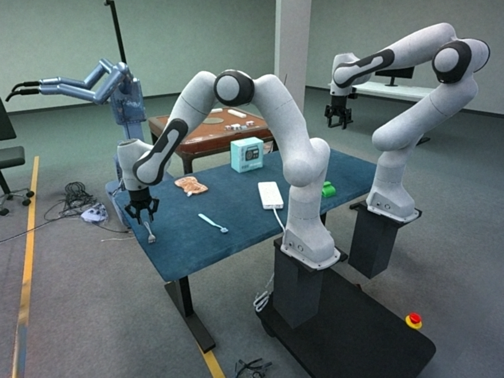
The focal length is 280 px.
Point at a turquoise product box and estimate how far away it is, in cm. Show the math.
Pixel: (246, 148)
Opposite edges: (230, 155), (263, 155)
Size in pixels = 263 - 230 = 33 px
Actual size ≈ 19.8 cm
Distance = focal length · actual size / size in pixels = 280 · 19.8 / 33 = 168.0 cm
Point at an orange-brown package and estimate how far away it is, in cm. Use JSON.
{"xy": [193, 186], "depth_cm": 149.9}
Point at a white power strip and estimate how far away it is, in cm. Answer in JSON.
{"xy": [270, 197], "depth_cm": 136.6}
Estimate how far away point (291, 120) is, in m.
0.842
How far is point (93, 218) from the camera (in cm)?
245.8
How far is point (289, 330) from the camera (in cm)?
137.6
